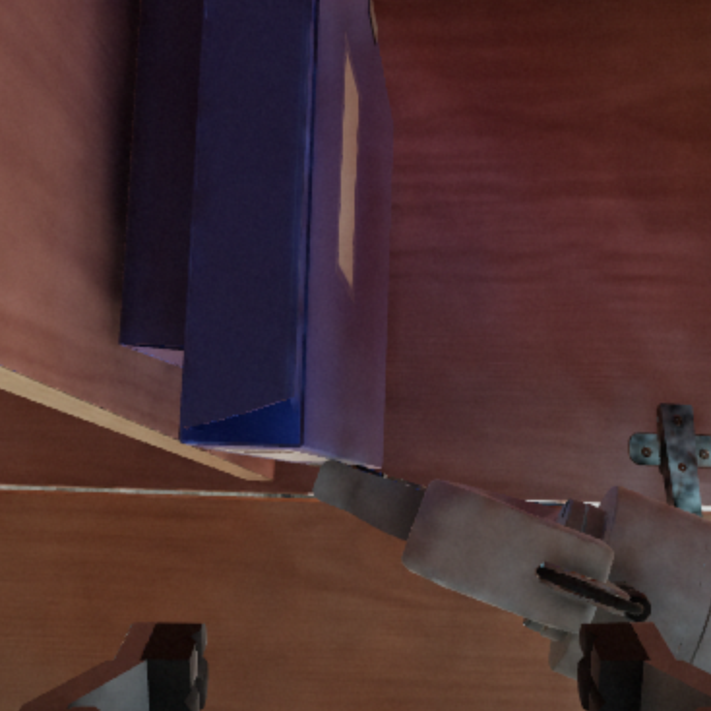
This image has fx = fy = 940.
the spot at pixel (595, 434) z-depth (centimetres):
62
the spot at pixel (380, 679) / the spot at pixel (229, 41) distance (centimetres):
45
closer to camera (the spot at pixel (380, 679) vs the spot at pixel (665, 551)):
spot at pixel (665, 551)
